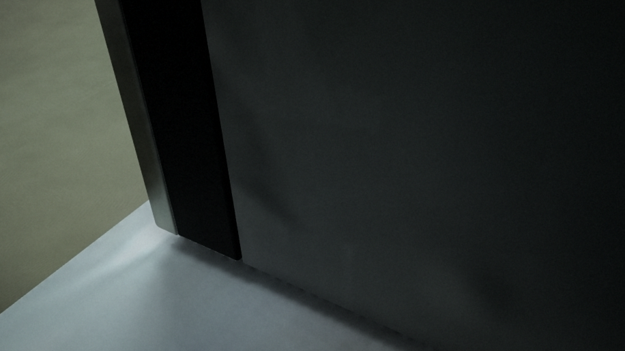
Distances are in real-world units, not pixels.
pixel x=186, y=106 / pixel x=439, y=305 distance: 3.7 in.
pixel x=186, y=106 depth (from camera): 7.0 in.
more remote of pixel x=212, y=60 and pixel x=258, y=231: Pixel x=258, y=231.
depth reading for pixel x=439, y=305: 6.6 in.
pixel x=559, y=209 range from camera: 5.1 in.
distance camera to pixel x=536, y=326: 5.9 in.
lens-to-pixel x=5, y=251 distance: 37.7 in.
